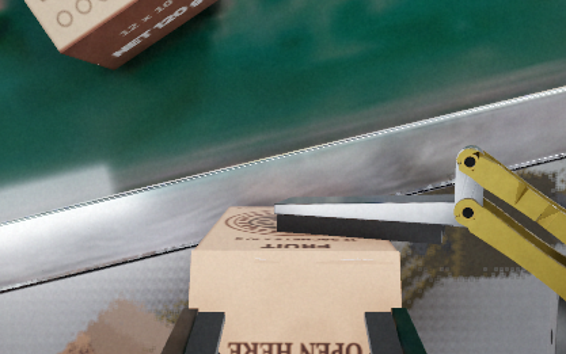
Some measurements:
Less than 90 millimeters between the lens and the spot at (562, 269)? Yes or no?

no

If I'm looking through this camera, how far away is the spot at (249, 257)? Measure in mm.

188 millimeters

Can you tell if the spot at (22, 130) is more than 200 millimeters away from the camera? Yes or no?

yes

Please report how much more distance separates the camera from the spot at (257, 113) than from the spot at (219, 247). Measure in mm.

111 millimeters

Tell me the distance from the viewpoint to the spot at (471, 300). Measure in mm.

315 millimeters

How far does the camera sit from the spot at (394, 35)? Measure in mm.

302 millimeters

